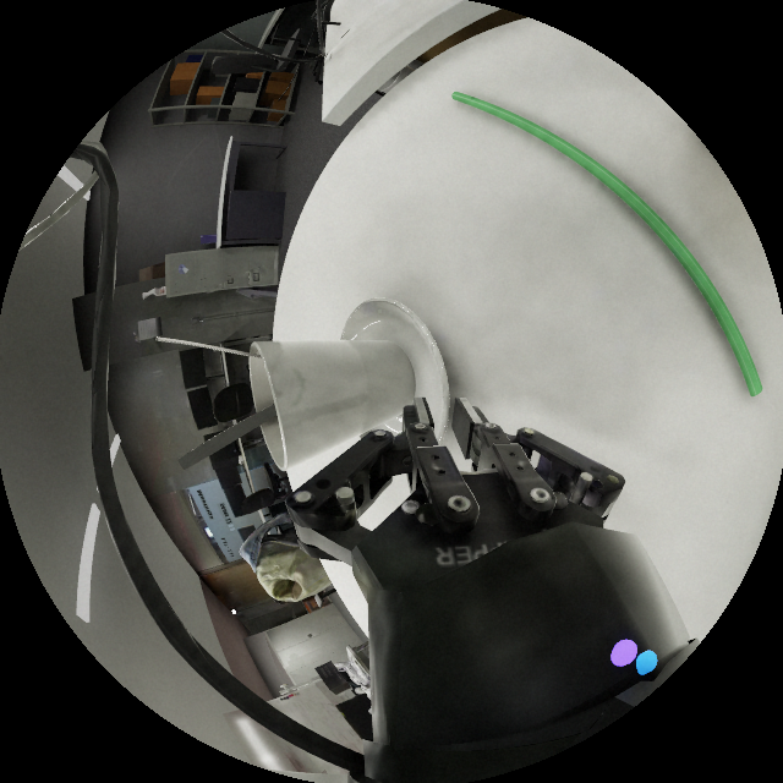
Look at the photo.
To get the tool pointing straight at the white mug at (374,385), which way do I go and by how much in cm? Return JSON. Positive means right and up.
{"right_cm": -4, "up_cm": 1}

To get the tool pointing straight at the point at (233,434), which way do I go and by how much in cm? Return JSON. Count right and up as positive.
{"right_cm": -16, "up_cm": -3}

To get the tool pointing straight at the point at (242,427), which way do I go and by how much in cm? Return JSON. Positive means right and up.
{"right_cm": -15, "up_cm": -2}

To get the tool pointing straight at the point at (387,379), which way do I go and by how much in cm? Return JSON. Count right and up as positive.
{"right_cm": -3, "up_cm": 1}

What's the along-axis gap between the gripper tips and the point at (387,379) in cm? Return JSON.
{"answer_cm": 2}

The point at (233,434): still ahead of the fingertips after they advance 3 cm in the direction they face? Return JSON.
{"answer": false}

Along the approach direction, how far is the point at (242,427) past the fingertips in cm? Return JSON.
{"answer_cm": 2}

